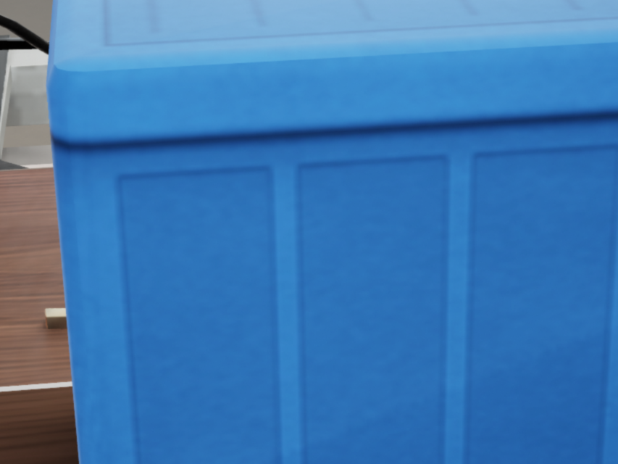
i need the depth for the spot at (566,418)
28.7 centimeters, roughly.
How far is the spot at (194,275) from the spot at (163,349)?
It comes to 1.4 centimeters.
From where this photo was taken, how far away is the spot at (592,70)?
26.1 centimeters from the camera.
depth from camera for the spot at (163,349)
27.1 centimeters from the camera.
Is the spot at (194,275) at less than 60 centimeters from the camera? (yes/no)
yes
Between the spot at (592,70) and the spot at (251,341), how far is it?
Looks like 7.2 centimeters.
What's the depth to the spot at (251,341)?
About 27.3 centimeters.
